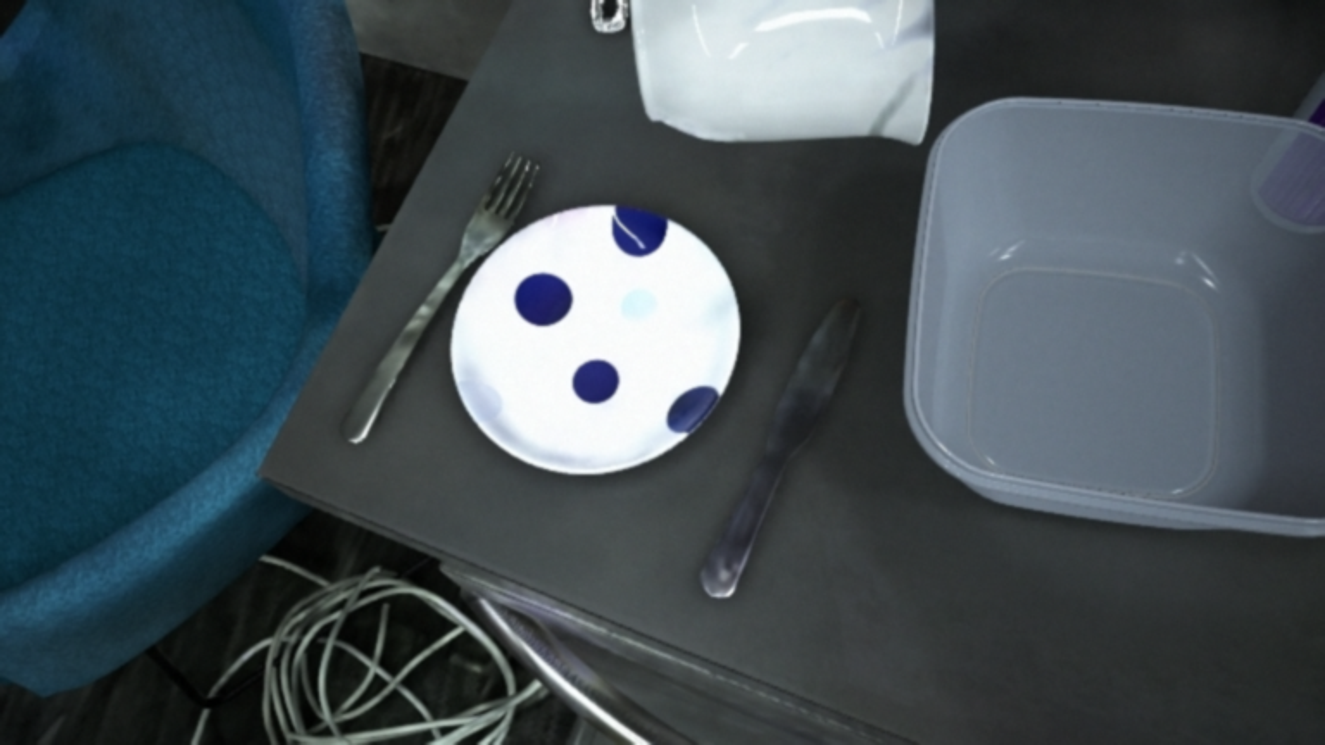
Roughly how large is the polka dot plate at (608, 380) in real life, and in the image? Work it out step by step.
Real size ≈ 13.8 cm
Opposite edges: (493, 441), (696, 238)
Size in pixels = sqrt((696 - 493)^2 + (441 - 238)^2) = 287 px
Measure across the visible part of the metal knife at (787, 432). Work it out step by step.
Real size ≈ 15.8 cm
Opposite edges: (708, 594), (853, 299)
Size in pixels = sqrt((853 - 708)^2 + (594 - 299)^2) = 329 px
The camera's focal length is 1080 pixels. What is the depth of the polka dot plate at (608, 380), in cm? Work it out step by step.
Depth = focal length * real size / size in pixels = 1080 * 13.8 / 287 = 51.9 cm
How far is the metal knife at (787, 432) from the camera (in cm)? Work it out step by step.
Depth = focal length * real size / size in pixels = 1080 * 15.8 / 329 = 51.9 cm
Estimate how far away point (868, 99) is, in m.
0.357
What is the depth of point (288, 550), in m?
1.431
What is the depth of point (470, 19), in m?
1.532
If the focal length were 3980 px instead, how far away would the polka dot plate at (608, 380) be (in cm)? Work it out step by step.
Depth = focal length * real size / size in pixels = 3980 * 13.8 / 287 = 191.4 cm
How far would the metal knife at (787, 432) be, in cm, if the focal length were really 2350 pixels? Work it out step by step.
Depth = focal length * real size / size in pixels = 2350 * 15.8 / 329 = 112.9 cm
